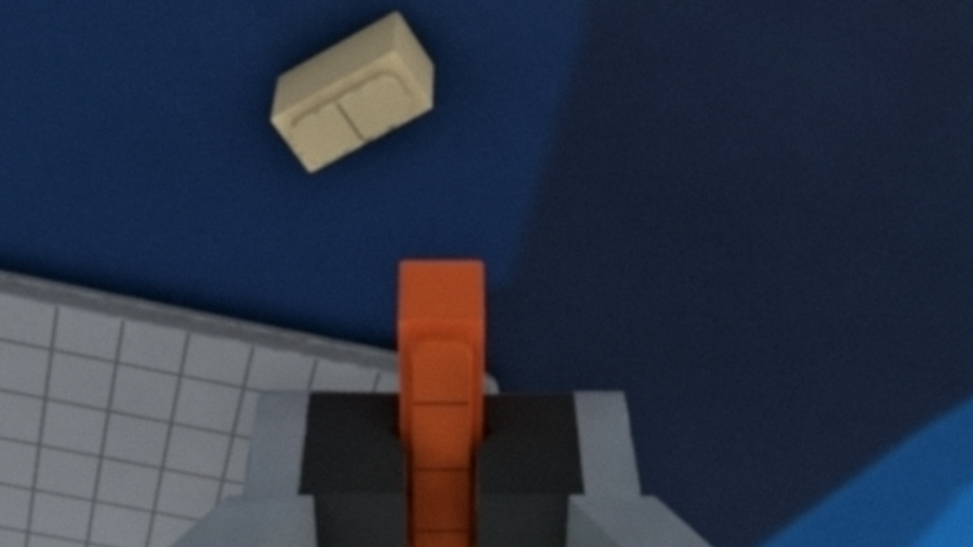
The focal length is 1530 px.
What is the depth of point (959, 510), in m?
0.21
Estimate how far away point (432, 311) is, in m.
0.14
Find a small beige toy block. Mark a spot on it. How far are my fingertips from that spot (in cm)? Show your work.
Where the fingertips would meet: pixel (441, 433), depth: about 15.6 cm
Small beige toy block: pixel (315, 127), depth: about 16.2 cm
Forward = object depth - fingertip depth = 16.2 - 15.6 = 0.6 cm
Right of the fingertips: about -1.3 cm
Down from the fingertips: about -3.2 cm
Straight-line distance = sqrt(forward^2 + right^2 + down^2) = sqrt(0.6^2 + (-1.3)^2 + (-3.2)^2) = 3.5 cm
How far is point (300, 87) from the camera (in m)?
0.17
